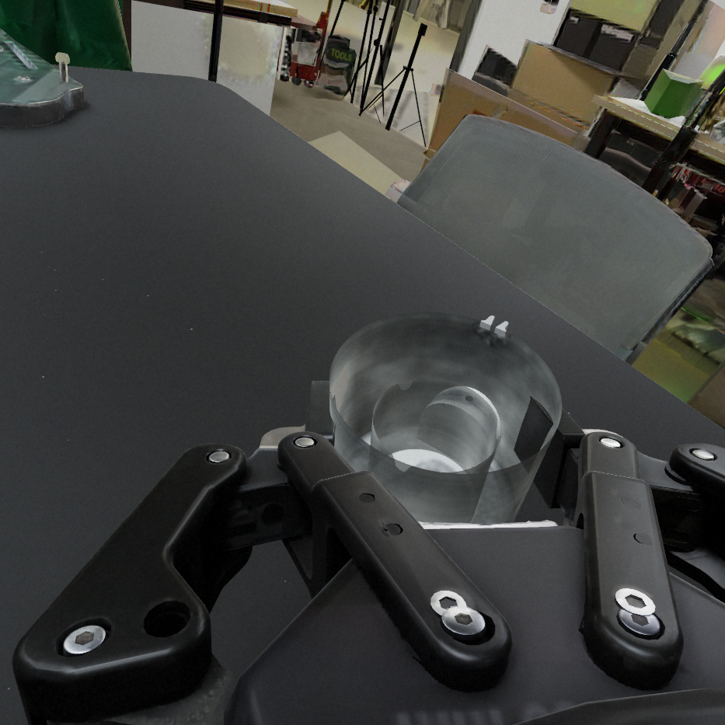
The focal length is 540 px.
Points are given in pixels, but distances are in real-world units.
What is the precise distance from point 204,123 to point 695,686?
0.735 meters

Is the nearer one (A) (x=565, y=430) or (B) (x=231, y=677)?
(B) (x=231, y=677)

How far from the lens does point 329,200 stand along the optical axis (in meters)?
0.590

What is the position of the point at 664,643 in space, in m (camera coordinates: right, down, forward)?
(0.038, 0.035, 0.067)

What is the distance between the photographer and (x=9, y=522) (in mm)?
229

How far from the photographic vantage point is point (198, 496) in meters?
0.100

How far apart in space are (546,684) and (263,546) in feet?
0.666

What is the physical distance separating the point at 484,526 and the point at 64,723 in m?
0.070

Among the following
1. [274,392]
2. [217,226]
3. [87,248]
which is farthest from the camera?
[217,226]

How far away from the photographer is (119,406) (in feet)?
0.964

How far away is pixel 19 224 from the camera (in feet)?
1.315

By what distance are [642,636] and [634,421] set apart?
1.282 feet

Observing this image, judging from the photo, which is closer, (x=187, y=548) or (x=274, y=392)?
(x=187, y=548)

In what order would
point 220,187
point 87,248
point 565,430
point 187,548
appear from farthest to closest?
point 220,187 > point 87,248 > point 565,430 > point 187,548

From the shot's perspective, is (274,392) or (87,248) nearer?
(274,392)

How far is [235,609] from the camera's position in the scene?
0.227 metres

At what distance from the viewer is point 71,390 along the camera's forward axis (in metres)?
0.294

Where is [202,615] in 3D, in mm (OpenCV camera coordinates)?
(-22, 35, 74)

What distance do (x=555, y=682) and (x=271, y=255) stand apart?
0.432m

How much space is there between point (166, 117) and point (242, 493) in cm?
66.6

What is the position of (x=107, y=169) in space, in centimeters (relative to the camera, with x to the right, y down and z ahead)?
(-24.1, -18.3, 50.8)

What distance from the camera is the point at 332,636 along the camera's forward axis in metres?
0.074

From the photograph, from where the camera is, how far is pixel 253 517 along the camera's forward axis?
4.56 inches
